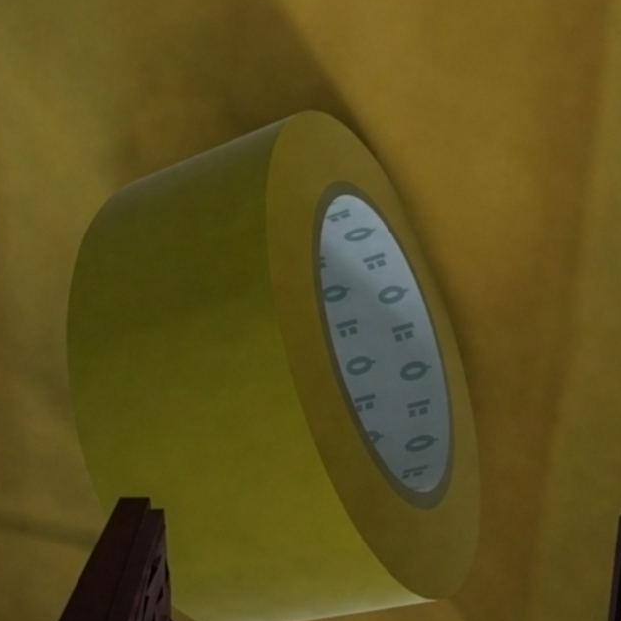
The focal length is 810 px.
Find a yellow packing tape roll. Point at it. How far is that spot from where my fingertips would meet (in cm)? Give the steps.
Where the fingertips would meet: pixel (392, 574), depth ≈ 10.5 cm
Yellow packing tape roll: pixel (272, 482), depth ≈ 15.3 cm
Forward = object depth - fingertip depth = 15.3 - 10.5 = 4.8 cm
Right of the fingertips ≈ -1.8 cm
Down from the fingertips ≈ 0.4 cm
Total distance = √(forward² + right² + down²) = √(4.8² + (-1.8)² + 0.4²) = 5.1 cm
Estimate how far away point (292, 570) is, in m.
0.162
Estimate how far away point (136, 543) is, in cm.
9.4
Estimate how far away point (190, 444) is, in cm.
15.7
